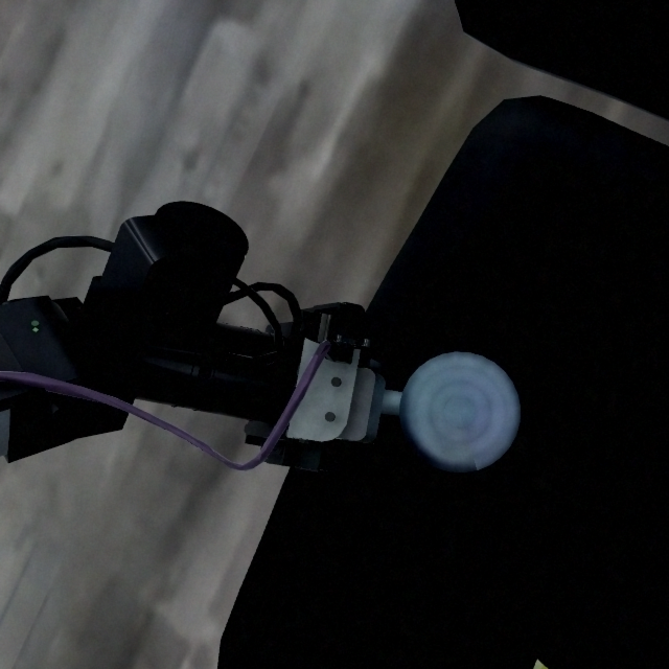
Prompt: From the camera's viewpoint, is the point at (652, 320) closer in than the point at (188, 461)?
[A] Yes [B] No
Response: A

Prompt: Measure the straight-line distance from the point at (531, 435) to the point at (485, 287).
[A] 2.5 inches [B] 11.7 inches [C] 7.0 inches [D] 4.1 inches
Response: D

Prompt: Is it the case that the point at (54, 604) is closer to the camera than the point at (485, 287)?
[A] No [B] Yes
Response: A

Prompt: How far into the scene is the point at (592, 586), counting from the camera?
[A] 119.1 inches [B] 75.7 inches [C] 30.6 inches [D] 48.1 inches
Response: C

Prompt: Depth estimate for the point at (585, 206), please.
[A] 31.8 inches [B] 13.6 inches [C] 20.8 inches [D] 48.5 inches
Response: A

